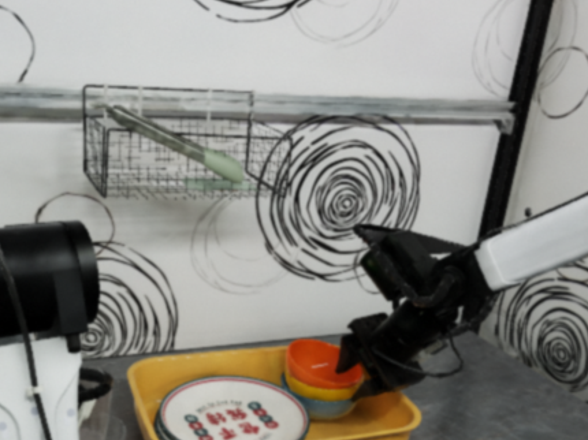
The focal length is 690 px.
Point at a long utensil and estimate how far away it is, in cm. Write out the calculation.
Pixel: (194, 152)
Edges: (95, 101), (243, 175)
Apparent span = sqrt((243 - 95)^2 + (175 - 101)^2) = 165 px
Actual span: about 21.4 cm
Distance = focal length * actual span / apparent span = 690 * 21.4 / 165 = 89.5 cm
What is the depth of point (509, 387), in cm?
111.6
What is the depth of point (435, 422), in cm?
99.8
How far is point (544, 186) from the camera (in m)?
1.225
